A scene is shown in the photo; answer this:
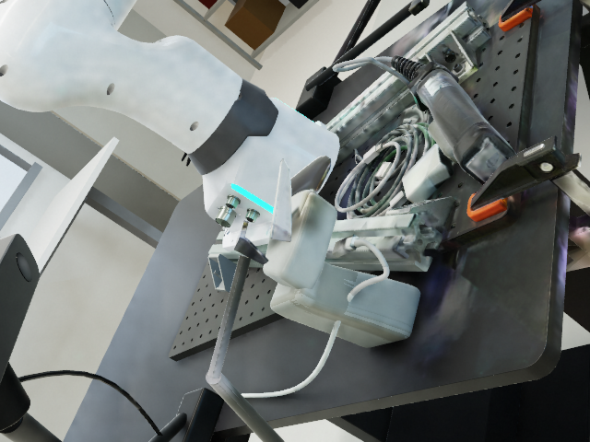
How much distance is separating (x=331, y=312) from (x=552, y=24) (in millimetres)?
398

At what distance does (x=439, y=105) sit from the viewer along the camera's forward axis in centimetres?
67.0

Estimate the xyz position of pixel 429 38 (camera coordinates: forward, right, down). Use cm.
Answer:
(81.5, 15.6, -21.3)

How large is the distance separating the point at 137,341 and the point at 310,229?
2.471 ft

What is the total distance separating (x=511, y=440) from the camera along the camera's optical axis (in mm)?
1241

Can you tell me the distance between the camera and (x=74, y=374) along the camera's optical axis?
1.929ft

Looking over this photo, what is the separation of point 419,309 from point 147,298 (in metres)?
0.80

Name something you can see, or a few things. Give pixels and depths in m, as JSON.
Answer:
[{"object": "light grey gadget", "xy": [297, 211], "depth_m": 0.575}, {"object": "white cable", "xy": [297, 387], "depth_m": 0.679}]

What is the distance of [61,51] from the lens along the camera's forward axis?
67.7 centimetres

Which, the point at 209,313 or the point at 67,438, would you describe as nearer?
the point at 209,313

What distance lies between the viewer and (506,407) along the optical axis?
1263 mm

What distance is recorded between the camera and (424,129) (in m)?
0.77

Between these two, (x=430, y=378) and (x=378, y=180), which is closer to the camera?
(x=430, y=378)

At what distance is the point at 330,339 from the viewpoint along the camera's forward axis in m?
0.58

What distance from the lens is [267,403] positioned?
745 mm

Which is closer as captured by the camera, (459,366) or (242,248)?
(242,248)

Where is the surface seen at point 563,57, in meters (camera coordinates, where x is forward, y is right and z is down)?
(0.670, 0.257, -0.156)

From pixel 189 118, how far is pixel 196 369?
36.3cm
